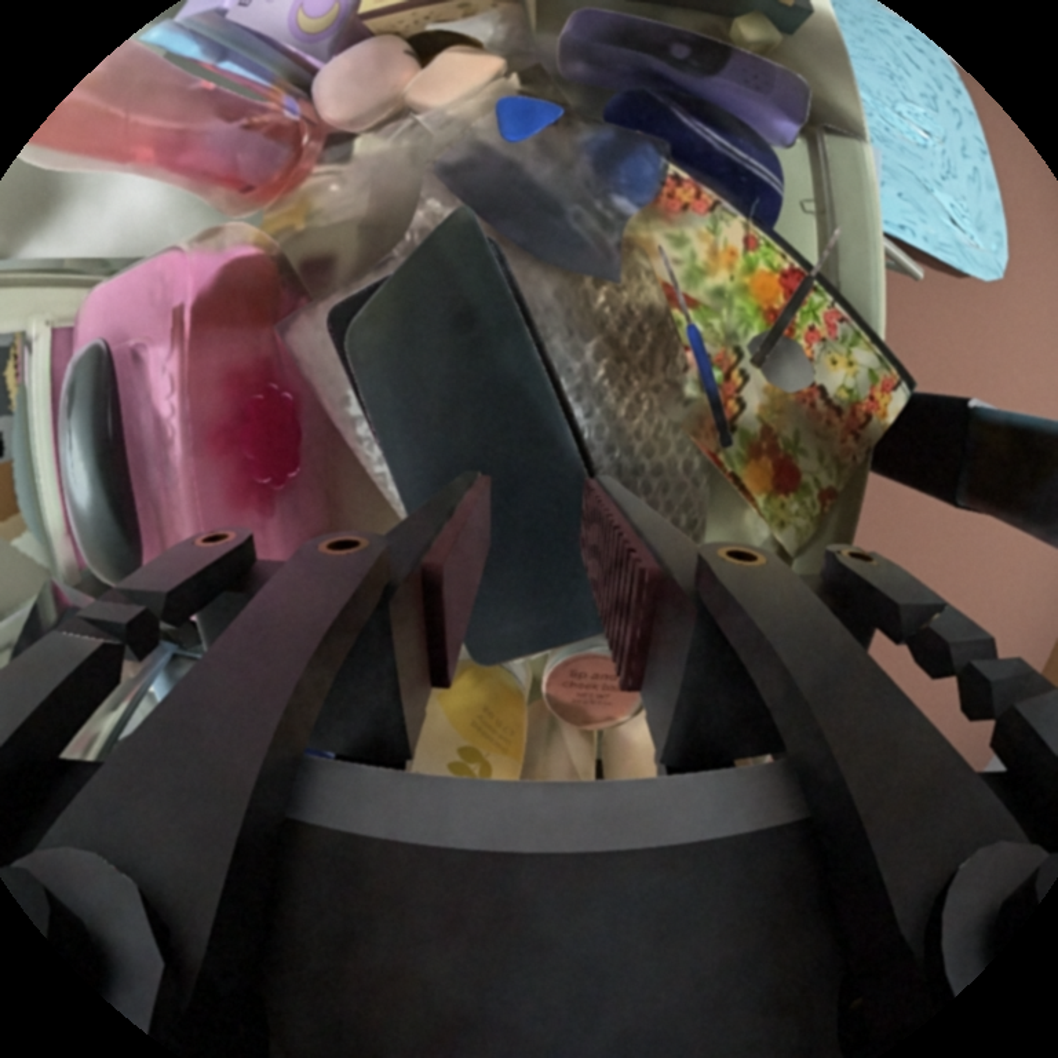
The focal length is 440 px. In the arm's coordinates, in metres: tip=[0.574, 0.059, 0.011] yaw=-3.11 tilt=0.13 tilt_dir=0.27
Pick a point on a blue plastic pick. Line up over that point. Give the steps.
Blue plastic pick: pixel (517, 115)
Where the gripper would land: (543, 497)
Error right in the image ≈ -0.014 m
Error up in the image ≈ 0.146 m
Image right, in the arm's axes = (cos(yaw), sin(yaw)) = (cos(-3.11), sin(-3.11)) = (-1.000, -0.032)
Image up, in the arm's axes = (-sin(yaw), cos(yaw)) = (0.032, -1.000)
Move = error right × image right + error up × image up = -0.014 × (-1.000, -0.032) + 0.146 × (0.032, -1.000) = (0.019, -0.146) m
New position = tip + move = (0.574, 0.059) + (0.019, -0.146) = (0.593, -0.087) m
Distance to move = √(0.019² + (-0.146)²) = 0.147 m
Already lined up (within 0.02 m)? 0.147 ≥ 0.02, so no
